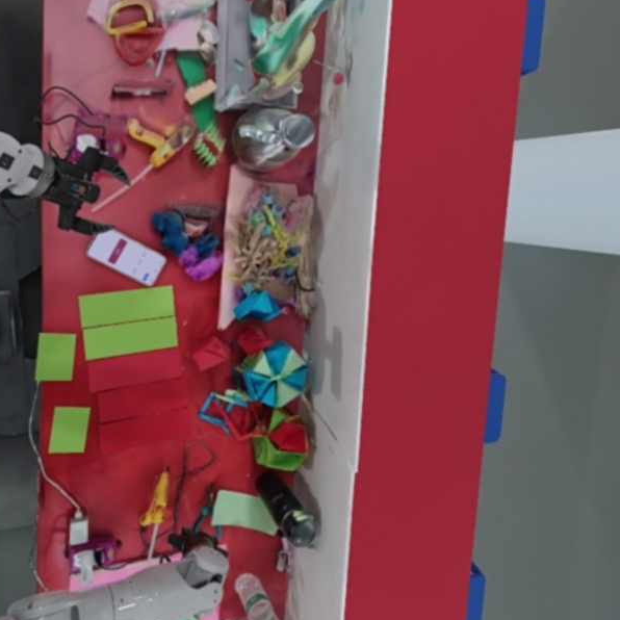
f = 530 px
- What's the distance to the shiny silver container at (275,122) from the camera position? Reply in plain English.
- I'd say 1.07 m.
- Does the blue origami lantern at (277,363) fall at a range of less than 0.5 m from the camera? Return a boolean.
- false
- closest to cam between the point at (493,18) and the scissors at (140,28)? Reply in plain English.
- Closer: the scissors at (140,28)
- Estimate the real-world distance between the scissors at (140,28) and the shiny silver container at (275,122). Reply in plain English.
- Close to 0.37 m.
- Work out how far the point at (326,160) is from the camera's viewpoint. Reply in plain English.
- Roughly 1.24 m from the viewpoint.
